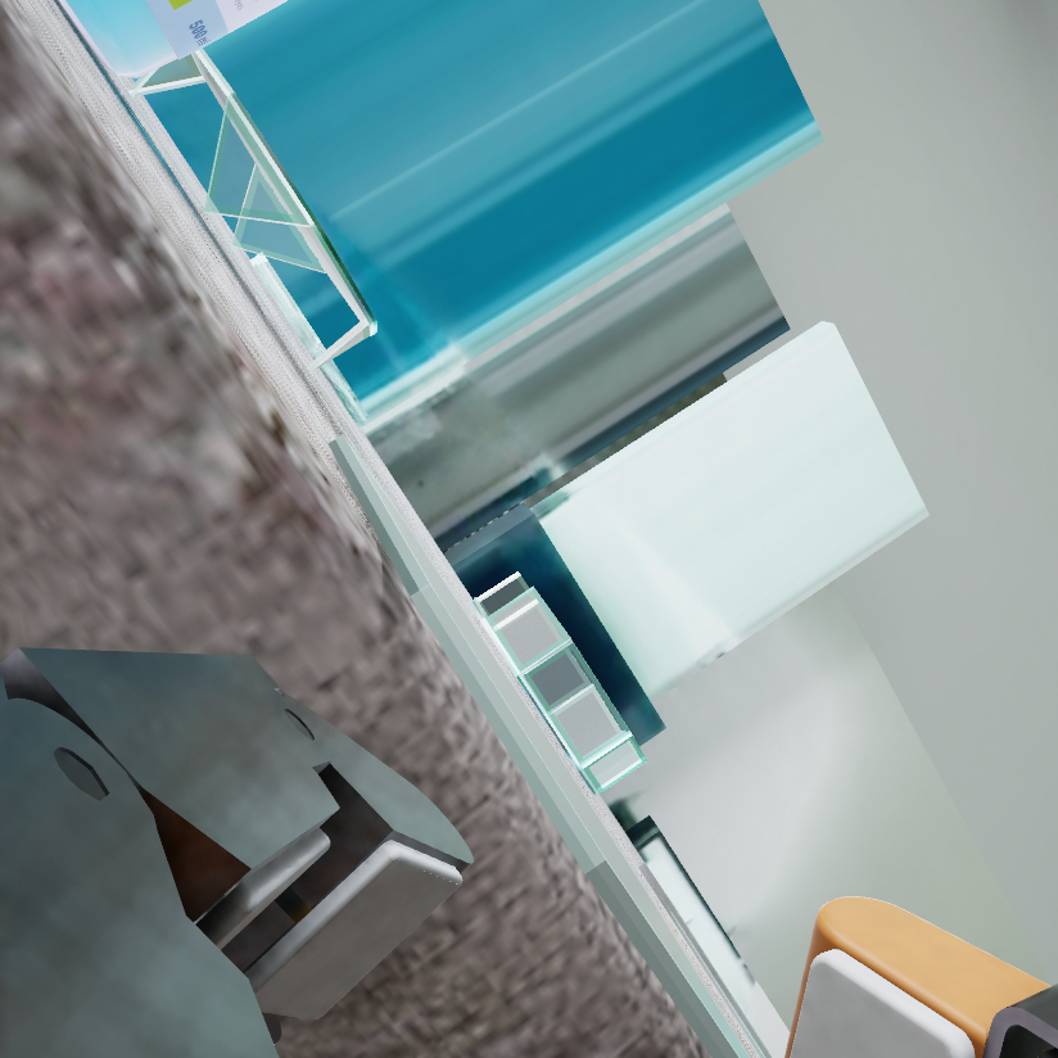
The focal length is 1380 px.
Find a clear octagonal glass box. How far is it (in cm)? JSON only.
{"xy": [578, 713], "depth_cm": 87.0}
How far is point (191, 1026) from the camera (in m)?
0.08
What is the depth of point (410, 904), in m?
0.17
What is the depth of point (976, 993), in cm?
17.0
